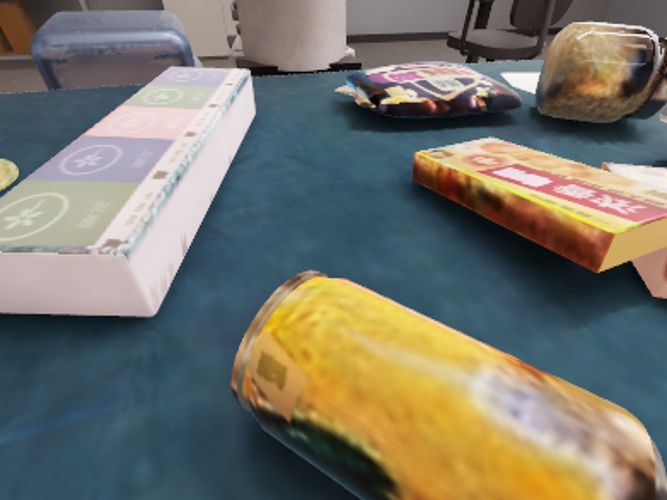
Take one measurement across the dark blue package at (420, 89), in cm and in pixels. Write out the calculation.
Physical size ≈ 18.8 cm
Edges: (334, 89), (511, 89)
Size in pixels = 511 − 334 = 177 px
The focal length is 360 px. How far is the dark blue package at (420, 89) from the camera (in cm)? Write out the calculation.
Depth = focal length × physical size / size in pixels = 360 × 18.8 / 177 = 38.2 cm
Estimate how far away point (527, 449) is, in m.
0.081
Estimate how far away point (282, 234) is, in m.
0.229
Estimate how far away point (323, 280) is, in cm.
12.1
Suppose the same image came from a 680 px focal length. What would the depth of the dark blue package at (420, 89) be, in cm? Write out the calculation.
Depth = focal length × physical size / size in pixels = 680 × 18.8 / 177 = 72.2 cm
